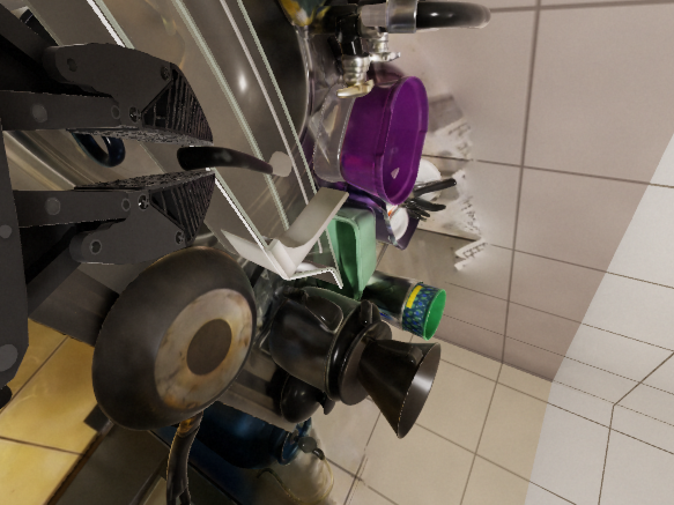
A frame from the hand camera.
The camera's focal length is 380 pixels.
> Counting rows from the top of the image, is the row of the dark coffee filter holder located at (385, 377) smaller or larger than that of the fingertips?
Larger
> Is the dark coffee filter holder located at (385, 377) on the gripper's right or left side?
right
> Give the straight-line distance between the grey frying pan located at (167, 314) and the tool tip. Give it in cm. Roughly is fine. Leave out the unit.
23
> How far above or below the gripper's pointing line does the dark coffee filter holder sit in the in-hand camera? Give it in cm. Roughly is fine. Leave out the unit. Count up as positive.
-29
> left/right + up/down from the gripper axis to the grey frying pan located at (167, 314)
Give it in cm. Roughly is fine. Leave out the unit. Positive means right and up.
(-12, -15)
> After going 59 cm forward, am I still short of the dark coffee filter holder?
No
